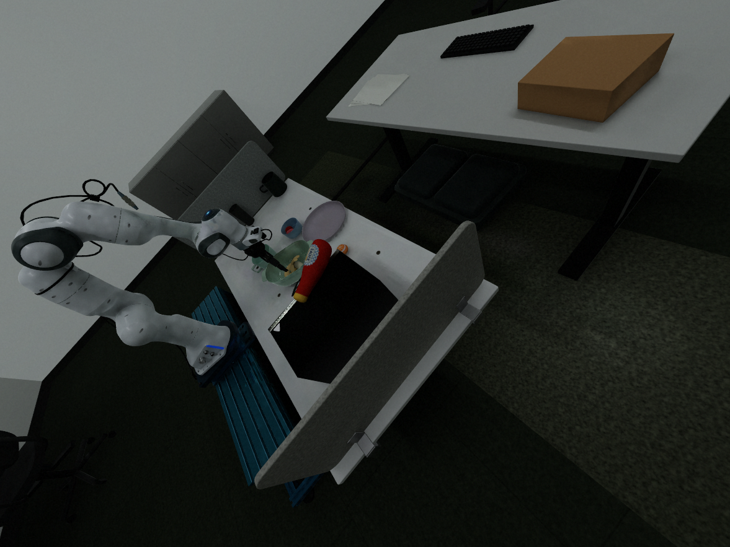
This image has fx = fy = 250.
From this vantage point, how far off is the mauve plate located at <317, 220> in inches?
Answer: 53.6
From the camera, how far is the brown box located at <612, 64> in inches?
Answer: 27.4
Camera-to-black keyboard located at <504, 41> range in inches?
Answer: 41.9
